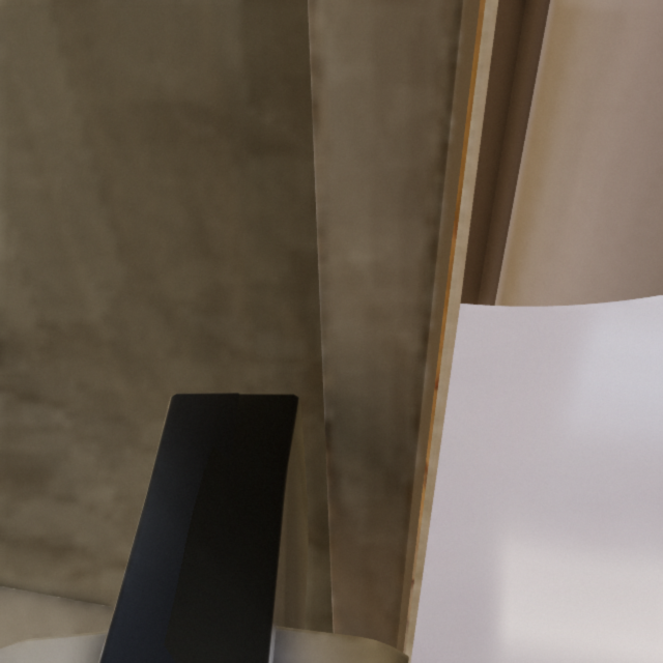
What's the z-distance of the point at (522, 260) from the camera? 212mm
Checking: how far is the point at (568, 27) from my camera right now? 170mm
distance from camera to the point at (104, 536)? 488mm
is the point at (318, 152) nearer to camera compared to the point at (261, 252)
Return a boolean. true
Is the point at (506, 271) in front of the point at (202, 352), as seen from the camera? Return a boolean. true
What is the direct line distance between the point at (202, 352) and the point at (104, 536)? 212mm
